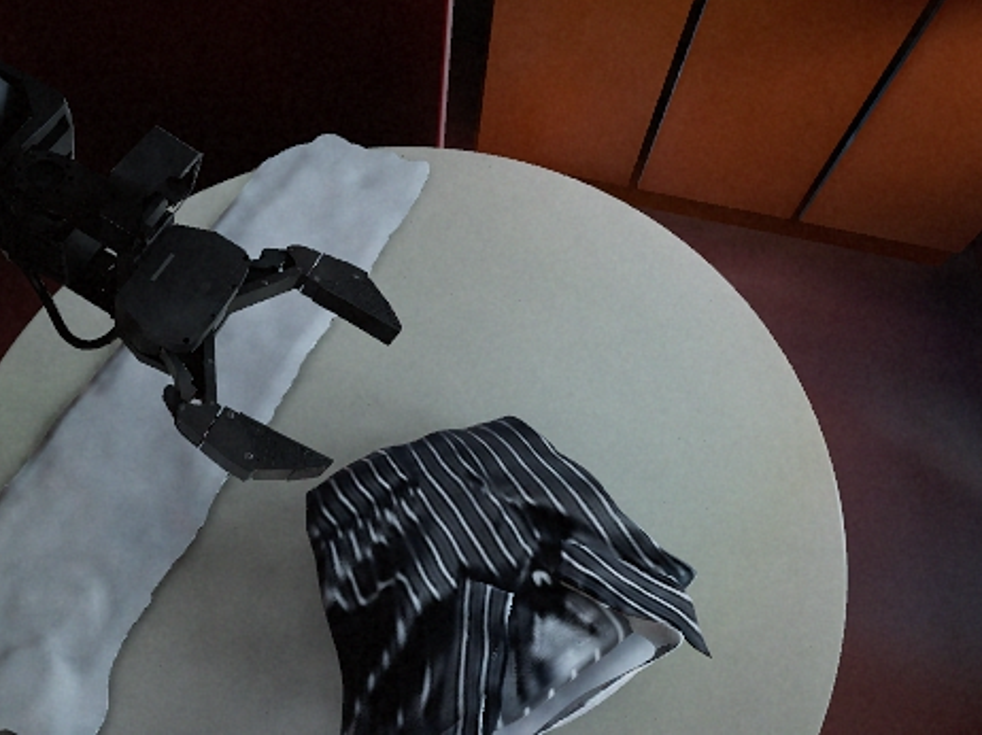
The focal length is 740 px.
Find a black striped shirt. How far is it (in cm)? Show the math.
Pixel: (489, 614)
Opposite edges: (323, 609), (667, 550)
Size in the image = sqrt((667 - 323)^2 + (609 - 550)^2) = 349 px
Actual size: about 24.7 cm
Depth = focal length * actual size / size in the image = 740 * 24.7 / 349 = 52.4 cm
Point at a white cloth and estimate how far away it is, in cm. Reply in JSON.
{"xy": [143, 481], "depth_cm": 62.7}
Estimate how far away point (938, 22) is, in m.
1.35
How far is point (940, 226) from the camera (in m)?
1.73
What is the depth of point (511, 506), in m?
0.55
